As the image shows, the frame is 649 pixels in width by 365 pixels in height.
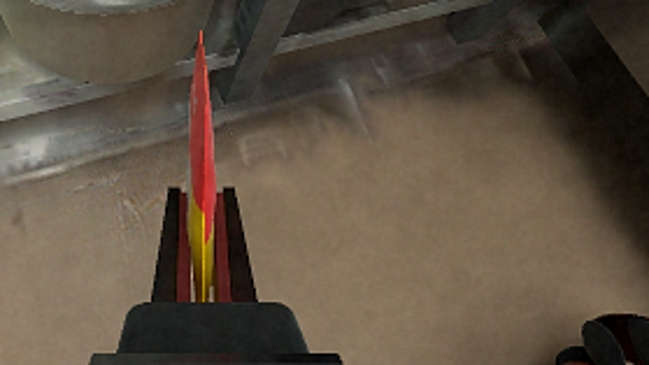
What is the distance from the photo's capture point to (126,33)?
383mm

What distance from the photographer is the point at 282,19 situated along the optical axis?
496mm

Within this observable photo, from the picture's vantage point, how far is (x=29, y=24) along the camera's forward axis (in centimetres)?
36.9

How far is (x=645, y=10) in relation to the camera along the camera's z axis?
600 millimetres

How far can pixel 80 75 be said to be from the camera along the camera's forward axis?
44.0 centimetres

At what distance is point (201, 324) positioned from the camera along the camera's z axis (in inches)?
2.63

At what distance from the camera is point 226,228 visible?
0.441ft
